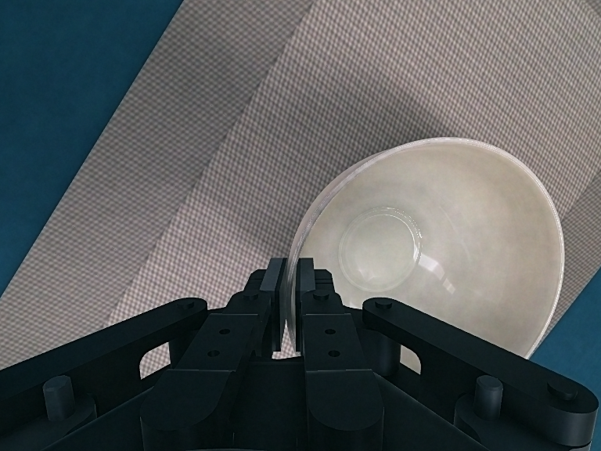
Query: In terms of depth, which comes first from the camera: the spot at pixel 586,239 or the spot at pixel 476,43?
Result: The spot at pixel 476,43.
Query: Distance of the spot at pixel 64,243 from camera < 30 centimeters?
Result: Yep.
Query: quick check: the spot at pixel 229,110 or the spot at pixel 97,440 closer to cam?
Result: The spot at pixel 97,440.
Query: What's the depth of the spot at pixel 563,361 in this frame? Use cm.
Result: Approx. 27.9 centimeters.
